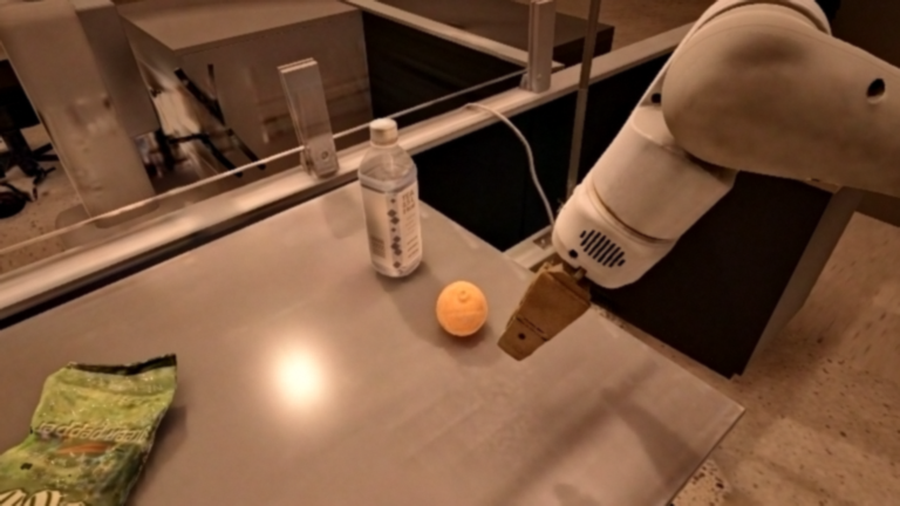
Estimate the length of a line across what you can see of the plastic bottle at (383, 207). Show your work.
Physical size: about 6.5 cm
Edge pixels: (363, 209), (418, 205)
Apparent size = sqrt((418 - 363)^2 + (209 - 205)^2) = 55 px
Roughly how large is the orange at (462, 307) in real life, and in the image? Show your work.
Physical size: about 5.8 cm
Edge pixels: (443, 327), (480, 290)
Apparent size = sqrt((480 - 443)^2 + (327 - 290)^2) = 52 px
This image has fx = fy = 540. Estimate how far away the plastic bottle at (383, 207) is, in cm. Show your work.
Depth = focal length * physical size / apparent size = 540 * 6.5 / 55 = 63.8 cm
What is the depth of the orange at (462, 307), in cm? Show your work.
Depth = focal length * physical size / apparent size = 540 * 5.8 / 52 = 60.2 cm
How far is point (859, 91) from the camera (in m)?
0.250
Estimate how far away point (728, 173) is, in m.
0.338
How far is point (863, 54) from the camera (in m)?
0.259
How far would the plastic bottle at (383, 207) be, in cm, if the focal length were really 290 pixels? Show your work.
Depth = focal length * physical size / apparent size = 290 * 6.5 / 55 = 34.3 cm
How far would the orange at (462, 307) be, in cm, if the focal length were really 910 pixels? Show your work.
Depth = focal length * physical size / apparent size = 910 * 5.8 / 52 = 101.5 cm
